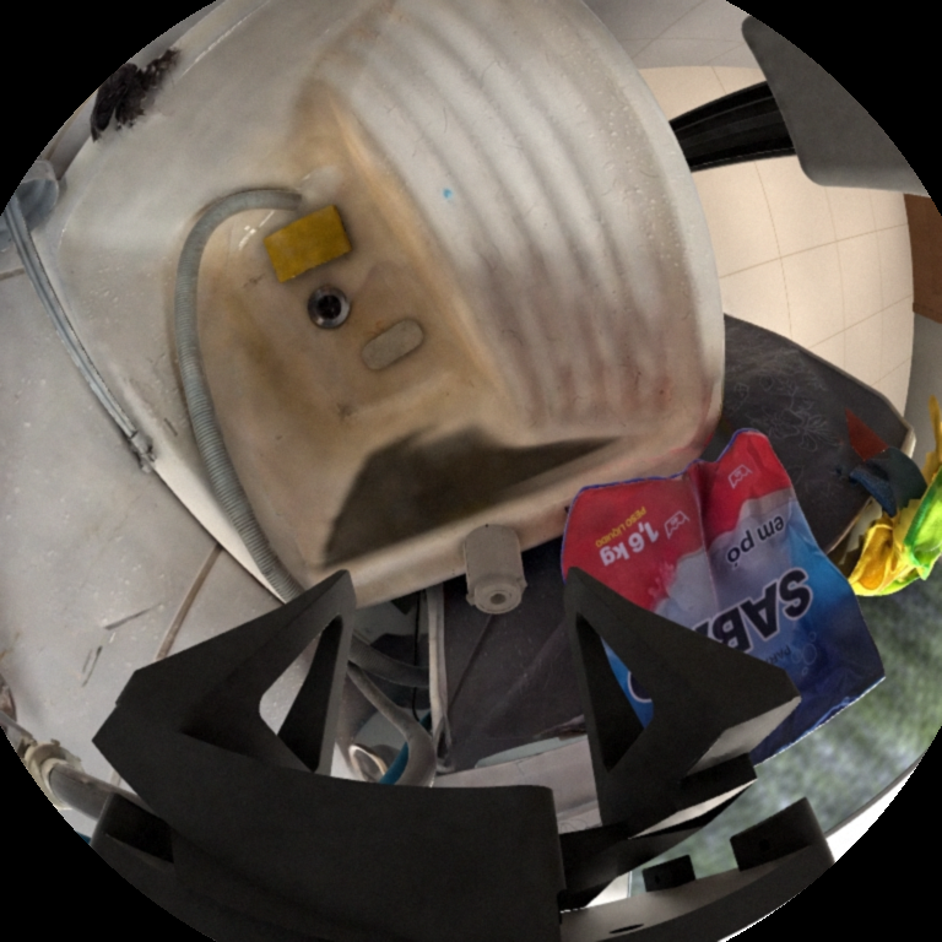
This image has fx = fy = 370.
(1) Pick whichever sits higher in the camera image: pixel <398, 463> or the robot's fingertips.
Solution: pixel <398, 463>
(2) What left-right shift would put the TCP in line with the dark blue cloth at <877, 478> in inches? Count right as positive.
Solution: +14.2
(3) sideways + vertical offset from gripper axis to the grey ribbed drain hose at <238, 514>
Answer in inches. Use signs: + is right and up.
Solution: -7.8, -2.8
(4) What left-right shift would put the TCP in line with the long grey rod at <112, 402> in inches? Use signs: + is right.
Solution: -11.3
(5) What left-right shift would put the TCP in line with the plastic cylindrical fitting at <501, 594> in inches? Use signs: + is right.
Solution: +1.1
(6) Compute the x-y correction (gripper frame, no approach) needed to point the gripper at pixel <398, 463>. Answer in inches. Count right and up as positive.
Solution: -3.1, -3.7
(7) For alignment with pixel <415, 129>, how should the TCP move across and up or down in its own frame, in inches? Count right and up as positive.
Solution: -1.4, +9.5
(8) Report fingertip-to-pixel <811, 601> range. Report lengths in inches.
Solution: 9.2
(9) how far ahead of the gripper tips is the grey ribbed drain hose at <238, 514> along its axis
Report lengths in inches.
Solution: 6.1
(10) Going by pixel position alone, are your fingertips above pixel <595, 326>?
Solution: no
